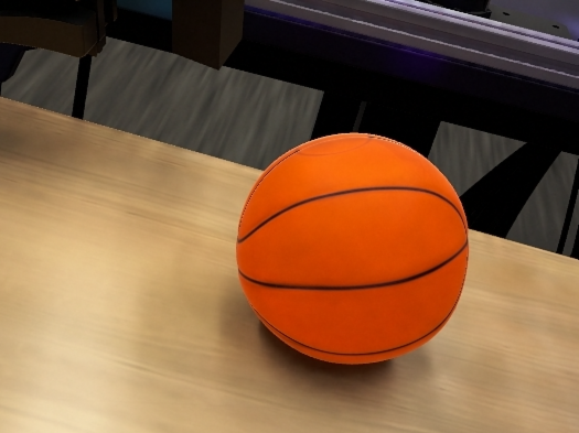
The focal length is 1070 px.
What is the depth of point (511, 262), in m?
0.517
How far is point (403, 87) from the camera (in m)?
0.764
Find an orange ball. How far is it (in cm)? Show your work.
Position in the image: (379, 241)
Opposite edges: (236, 249), (468, 249)
Size in the image = 468 − 236 = 232 px
Real size ≈ 8.5 cm
Distance from the camera = focal length × real size / size in the image = 1070 × 8.5 / 232 = 39.2 cm
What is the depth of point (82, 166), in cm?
50.4
